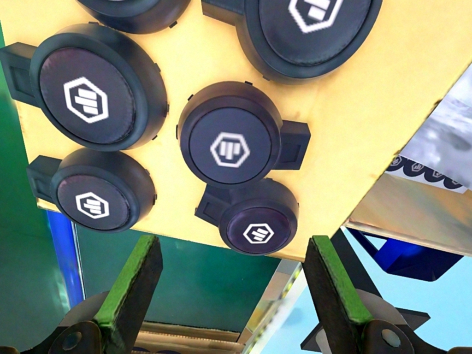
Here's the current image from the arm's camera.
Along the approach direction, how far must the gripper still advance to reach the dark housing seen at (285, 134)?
~8.2 centimetres
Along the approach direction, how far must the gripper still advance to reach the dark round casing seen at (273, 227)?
~7.9 centimetres
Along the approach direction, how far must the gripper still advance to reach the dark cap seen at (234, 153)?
~7.2 centimetres
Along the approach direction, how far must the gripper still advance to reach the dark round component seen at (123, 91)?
~7.3 centimetres
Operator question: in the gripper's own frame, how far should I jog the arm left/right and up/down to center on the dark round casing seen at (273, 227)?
right 3.9 centimetres; down 6.0 centimetres
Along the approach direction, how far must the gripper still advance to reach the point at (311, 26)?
~6.8 centimetres
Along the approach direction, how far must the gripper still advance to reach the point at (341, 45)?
~7.1 centimetres
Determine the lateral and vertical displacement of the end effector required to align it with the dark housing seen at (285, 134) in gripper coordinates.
right 4.1 centimetres; up 3.4 centimetres
